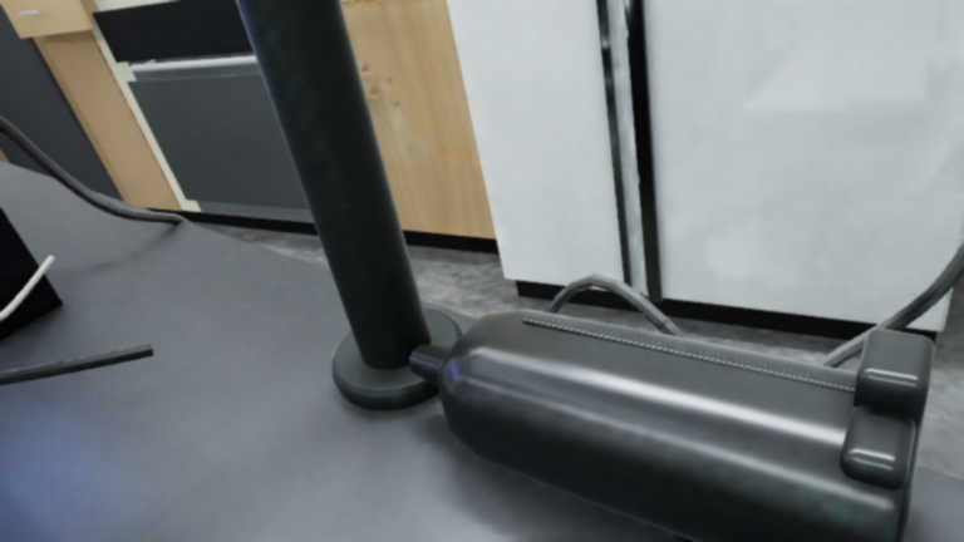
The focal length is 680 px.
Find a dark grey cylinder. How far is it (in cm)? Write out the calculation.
Pixel: (520, 398)
Edges: (445, 416), (921, 442)
Size in the image = √((921 − 445)² + (442 − 416)²) = 477 px
True size ≈ 11.5 cm
Distance = focal length × true size ÷ size in the image = 680 × 11.5 ÷ 477 = 16.4 cm
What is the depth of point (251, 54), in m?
1.719
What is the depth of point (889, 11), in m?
0.935
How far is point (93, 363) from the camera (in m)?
0.196
